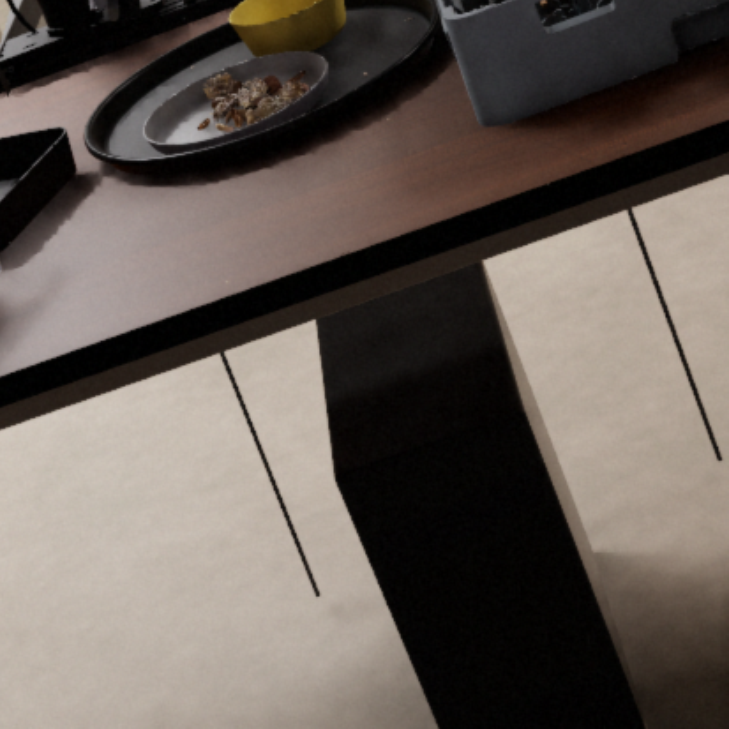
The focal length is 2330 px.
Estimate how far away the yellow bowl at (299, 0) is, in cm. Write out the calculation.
True size: about 10.9 cm
Edges: (236, 30), (344, 3)
Size in the image = sqrt((344 - 236)^2 + (30 - 3)^2) = 111 px
Distance from the camera = focal length * true size / size in the image = 2330 * 10.9 / 111 = 228.8 cm
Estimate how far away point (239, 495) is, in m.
3.126
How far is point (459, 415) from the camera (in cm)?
220.3
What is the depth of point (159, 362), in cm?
192.5
